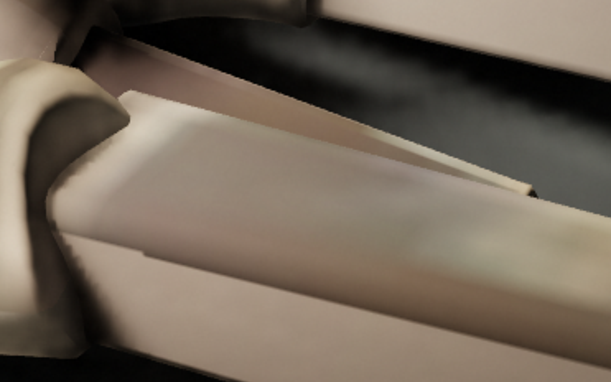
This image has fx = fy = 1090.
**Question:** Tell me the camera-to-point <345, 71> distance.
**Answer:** 20.3 cm

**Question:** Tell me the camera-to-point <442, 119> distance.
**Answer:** 19.2 cm

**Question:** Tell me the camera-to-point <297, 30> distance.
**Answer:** 21.3 cm

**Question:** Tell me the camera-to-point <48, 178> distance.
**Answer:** 12.0 cm

